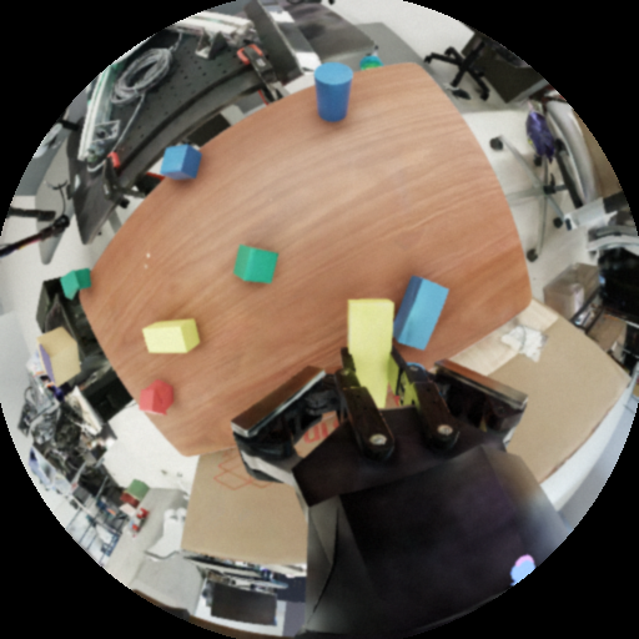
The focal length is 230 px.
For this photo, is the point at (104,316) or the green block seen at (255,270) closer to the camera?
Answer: The green block seen at (255,270)
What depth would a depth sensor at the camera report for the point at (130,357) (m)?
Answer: Around 0.25 meters
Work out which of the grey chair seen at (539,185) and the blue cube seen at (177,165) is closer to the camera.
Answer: The blue cube
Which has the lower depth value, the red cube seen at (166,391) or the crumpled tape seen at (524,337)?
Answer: The crumpled tape
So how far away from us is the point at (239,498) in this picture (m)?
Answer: Around 0.22 meters
